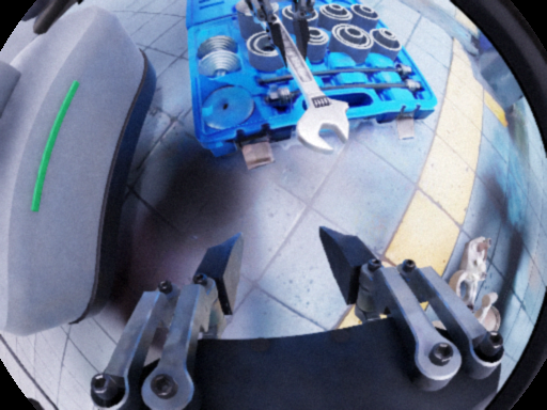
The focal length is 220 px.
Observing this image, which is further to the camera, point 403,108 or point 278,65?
point 278,65

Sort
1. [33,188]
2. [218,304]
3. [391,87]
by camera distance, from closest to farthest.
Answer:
[218,304], [33,188], [391,87]

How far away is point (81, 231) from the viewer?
20.7 centimetres

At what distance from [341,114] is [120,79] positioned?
317mm

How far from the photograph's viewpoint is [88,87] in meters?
0.173

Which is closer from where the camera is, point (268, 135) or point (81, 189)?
point (81, 189)

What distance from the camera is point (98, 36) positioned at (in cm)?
15.7

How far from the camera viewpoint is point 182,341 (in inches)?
1.49

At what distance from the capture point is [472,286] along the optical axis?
28.3 cm

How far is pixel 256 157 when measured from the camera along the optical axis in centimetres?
34.9

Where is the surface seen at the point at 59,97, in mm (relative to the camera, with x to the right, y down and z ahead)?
(-247, -124, 137)

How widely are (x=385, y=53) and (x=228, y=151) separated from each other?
395mm

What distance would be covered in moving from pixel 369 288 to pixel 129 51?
1.374 ft

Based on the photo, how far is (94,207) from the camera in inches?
9.11

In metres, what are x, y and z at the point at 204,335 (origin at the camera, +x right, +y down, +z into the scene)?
(-0.025, 0.047, 0.065)

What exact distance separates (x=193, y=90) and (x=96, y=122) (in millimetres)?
180

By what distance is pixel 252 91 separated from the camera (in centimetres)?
33.1

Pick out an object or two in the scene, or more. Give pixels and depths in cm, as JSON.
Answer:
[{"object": "dark metal rod", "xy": [362, 69], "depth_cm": 34.6}, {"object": "grey metal mechanical component", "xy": [470, 270], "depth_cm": 29.1}, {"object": "silver adjustable wrench", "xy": [316, 113], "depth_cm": 20.6}, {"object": "press sleeve", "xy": [334, 43], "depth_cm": 33.8}]
